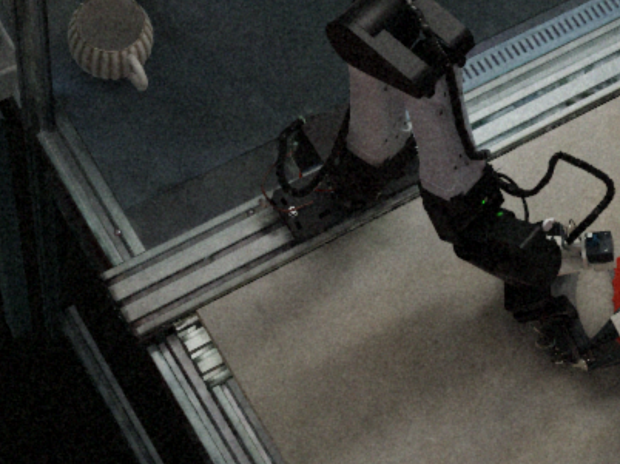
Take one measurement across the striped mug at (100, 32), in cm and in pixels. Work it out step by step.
Actual span ≈ 10.0 cm
Opposite edges: (69, 23), (151, 48)
Span in pixels = √((151 - 69)² + (48 - 23)²) = 86 px
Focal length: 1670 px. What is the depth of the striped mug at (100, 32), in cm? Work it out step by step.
Depth = focal length · actual span / span in pixels = 1670 · 10.0 / 86 = 194.2 cm
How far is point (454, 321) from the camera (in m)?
2.02
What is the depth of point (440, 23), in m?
1.72
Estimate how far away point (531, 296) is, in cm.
196.3
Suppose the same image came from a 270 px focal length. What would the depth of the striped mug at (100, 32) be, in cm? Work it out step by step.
Depth = focal length · actual span / span in pixels = 270 · 10.0 / 86 = 31.4 cm
